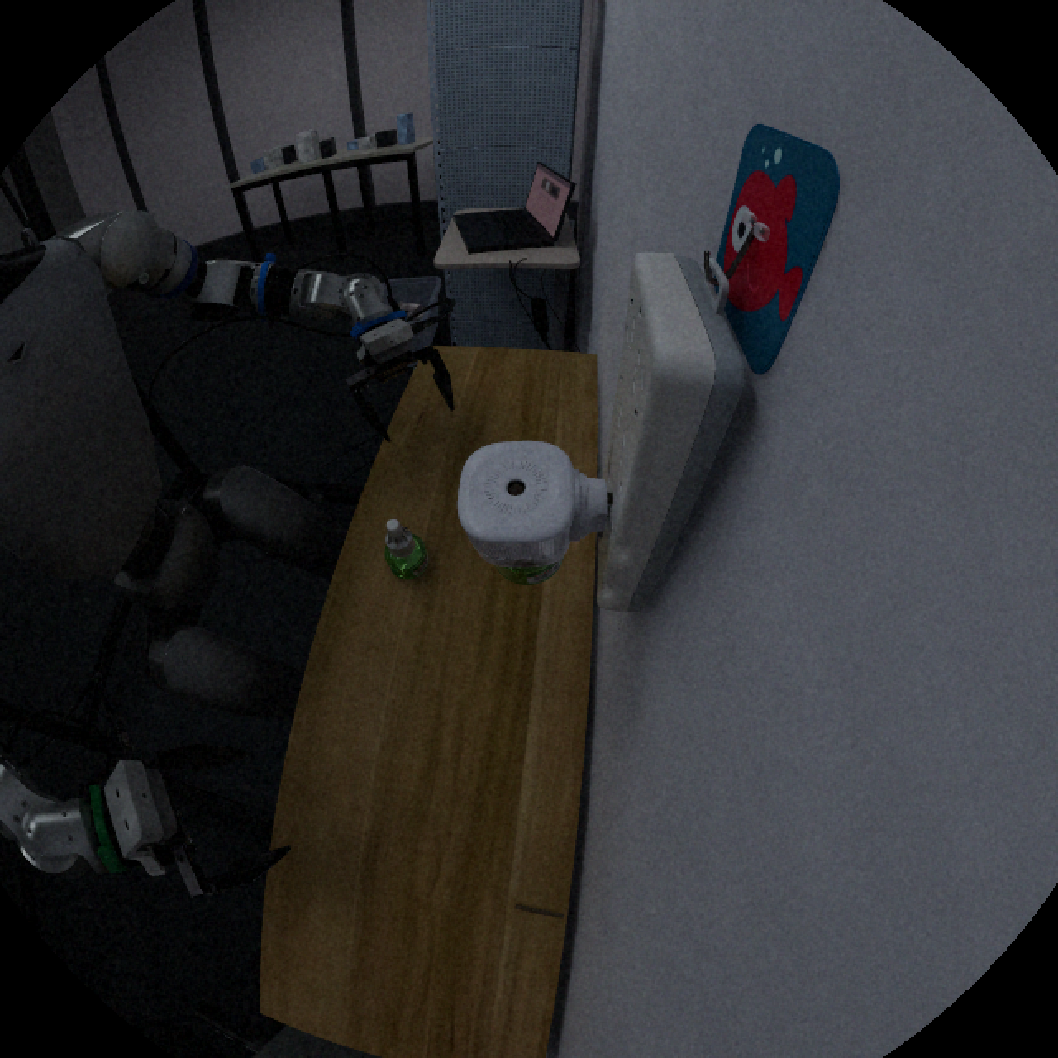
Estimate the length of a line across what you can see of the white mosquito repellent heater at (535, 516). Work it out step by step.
Real size: about 6.2 cm
Endpoints: (535, 441), (535, 567)
Size in the image = 567 - 441 = 126 px
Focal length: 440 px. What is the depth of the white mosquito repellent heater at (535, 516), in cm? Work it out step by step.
Depth = focal length * real size / size in the image = 440 * 6.2 / 126 = 21.7 cm
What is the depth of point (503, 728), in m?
0.386
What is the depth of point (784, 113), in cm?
7.0
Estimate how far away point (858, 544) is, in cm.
6.9
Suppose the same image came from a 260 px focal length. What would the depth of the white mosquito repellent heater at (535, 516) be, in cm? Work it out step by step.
Depth = focal length * real size / size in the image = 260 * 6.2 / 126 = 12.8 cm
